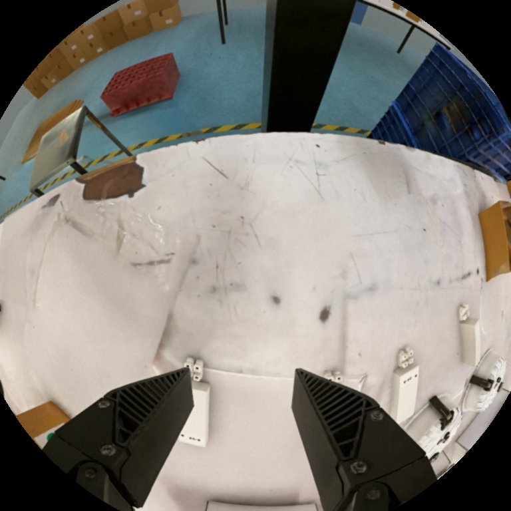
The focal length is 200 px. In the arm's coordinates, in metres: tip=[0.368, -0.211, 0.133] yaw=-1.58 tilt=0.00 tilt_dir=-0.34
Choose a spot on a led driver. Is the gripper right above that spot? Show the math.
Led driver: pixel (406, 392)
Going straight down, the gripper lands at: (248, 336)
Error right in the picture ≈ 0.208 m
Error up in the picture ≈ -0.100 m
Picture right, in the arm's axes = (cos(yaw), sin(yaw)) = (cos(-1.58), sin(-1.58)) = (-0.009, -1.000)
Picture up, in the arm's axes = (-sin(yaw), cos(yaw)) = (1.000, -0.009)
Move = error right × picture right + error up × picture up = 0.208 × (-0.009, -1.000) + (-0.100) × (1.000, -0.009) = (-0.102, -0.207) m
Target = tip + move = (0.368, -0.211) + (-0.102, -0.207) = (0.266, -0.418) m
Distance to move = √((-0.102)² + (-0.207)²) = 0.231 m
Lined up (within 0.02 m)? 0.231 ≥ 0.02, so no
